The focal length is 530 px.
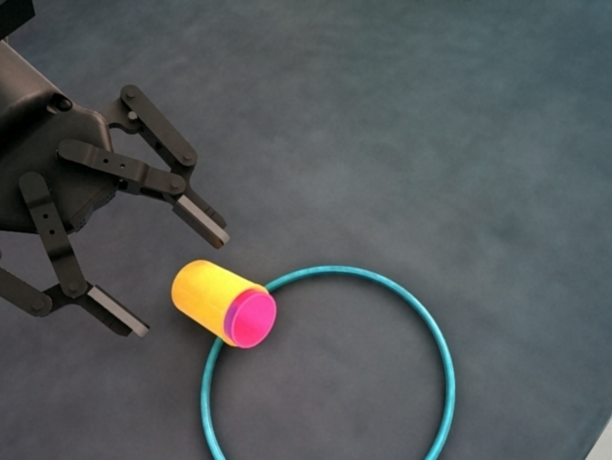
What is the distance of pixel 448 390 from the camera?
0.282 m

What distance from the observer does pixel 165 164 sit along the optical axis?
1.382 ft

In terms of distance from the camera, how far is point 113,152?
29.8cm

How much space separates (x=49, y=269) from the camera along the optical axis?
15.11 inches

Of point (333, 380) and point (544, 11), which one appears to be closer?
point (333, 380)

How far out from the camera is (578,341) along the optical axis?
28.8 cm

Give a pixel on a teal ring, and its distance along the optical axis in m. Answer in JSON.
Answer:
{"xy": [411, 298], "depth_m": 0.314}

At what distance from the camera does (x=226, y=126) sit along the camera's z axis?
0.433 meters

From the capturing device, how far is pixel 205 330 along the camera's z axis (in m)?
0.334

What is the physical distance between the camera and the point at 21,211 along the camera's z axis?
11.14 inches

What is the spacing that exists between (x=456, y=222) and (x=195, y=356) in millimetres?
187

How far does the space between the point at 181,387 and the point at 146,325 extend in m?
0.048

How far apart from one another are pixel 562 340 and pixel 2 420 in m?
0.334

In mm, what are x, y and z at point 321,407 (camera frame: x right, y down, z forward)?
(9, 99, 294)

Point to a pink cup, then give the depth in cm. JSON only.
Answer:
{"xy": [238, 324], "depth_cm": 31.9}

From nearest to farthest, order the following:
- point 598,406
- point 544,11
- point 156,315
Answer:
point 598,406
point 156,315
point 544,11

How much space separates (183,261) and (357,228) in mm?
122

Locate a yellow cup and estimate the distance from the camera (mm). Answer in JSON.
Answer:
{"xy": [207, 282], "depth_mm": 306}

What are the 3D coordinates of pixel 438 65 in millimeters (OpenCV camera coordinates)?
(109, -135, 428)
